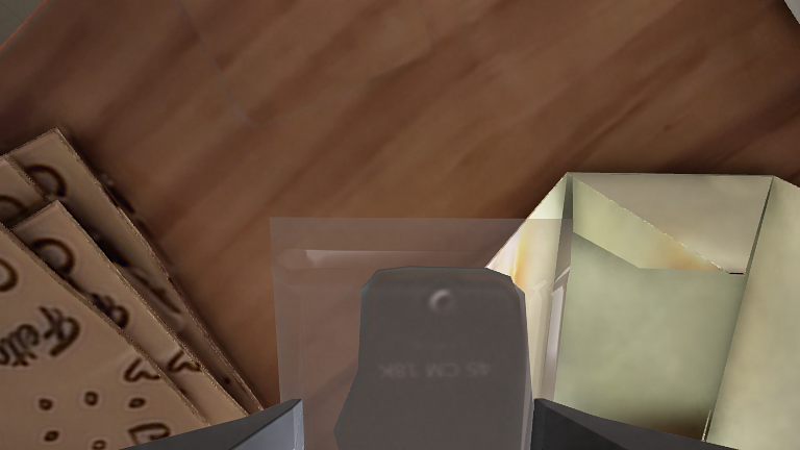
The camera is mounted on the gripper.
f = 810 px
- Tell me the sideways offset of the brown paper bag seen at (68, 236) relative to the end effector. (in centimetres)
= left by 12.1
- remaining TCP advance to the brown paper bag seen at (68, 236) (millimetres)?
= 99
